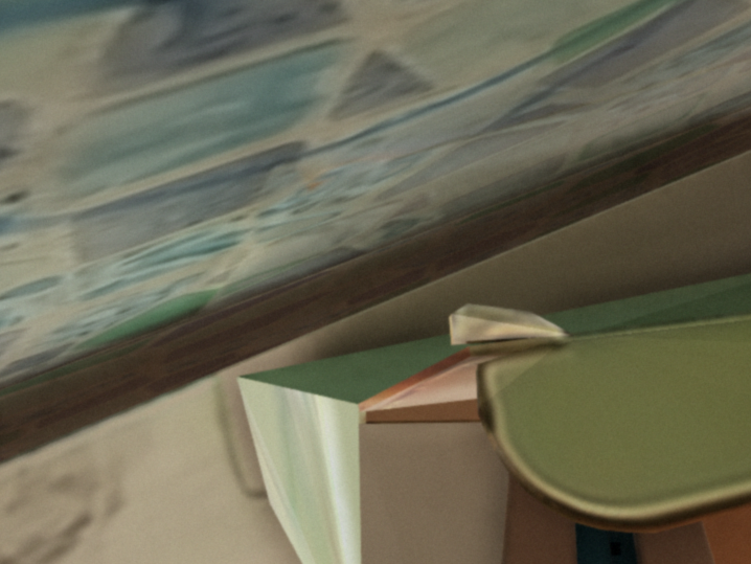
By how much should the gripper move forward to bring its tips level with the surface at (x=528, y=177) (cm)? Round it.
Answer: 8
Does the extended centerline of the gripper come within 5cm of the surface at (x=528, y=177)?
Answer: yes
